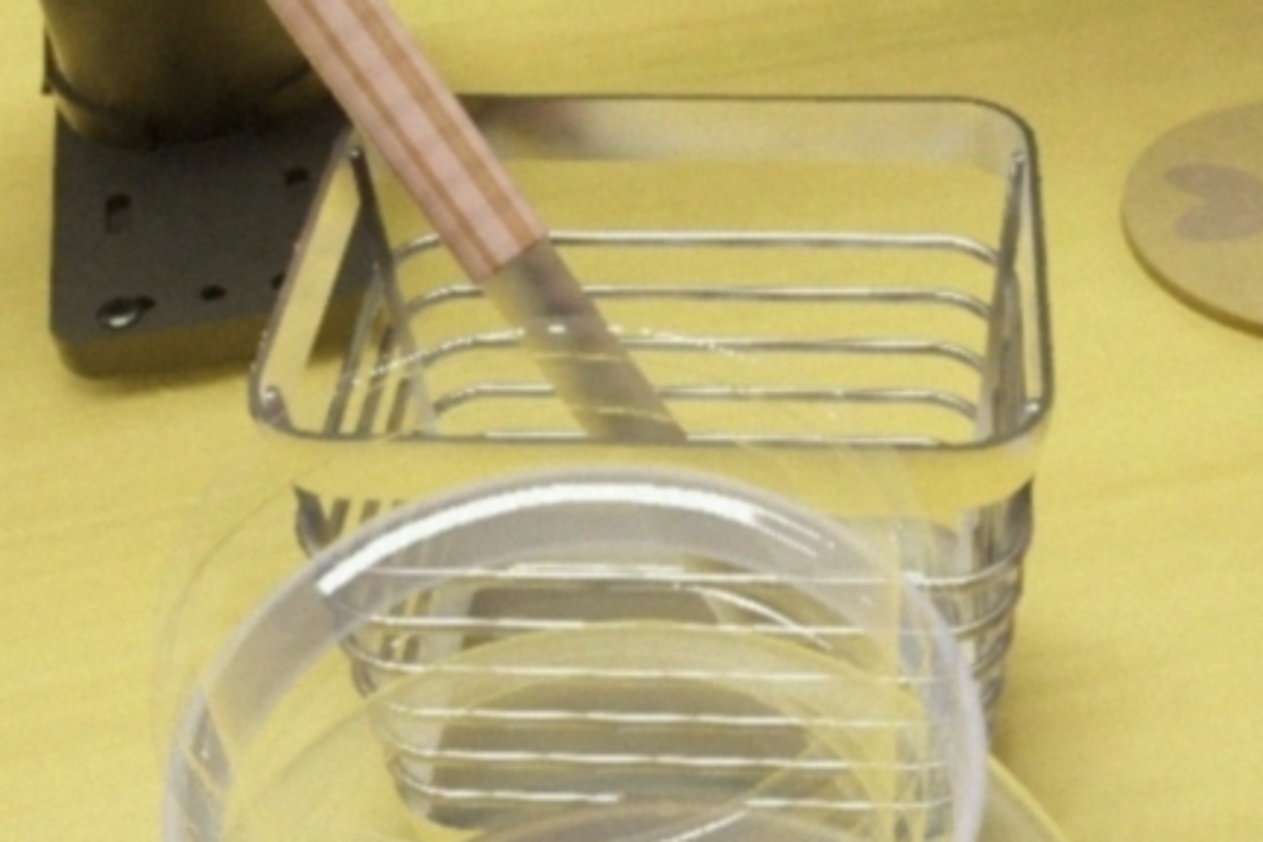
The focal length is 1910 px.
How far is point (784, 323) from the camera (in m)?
0.419
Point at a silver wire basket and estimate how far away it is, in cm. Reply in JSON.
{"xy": [980, 127], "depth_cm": 29.2}
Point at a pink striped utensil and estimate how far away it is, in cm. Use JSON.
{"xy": [384, 65], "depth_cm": 27.9}
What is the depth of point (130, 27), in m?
0.425
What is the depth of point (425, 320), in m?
0.424
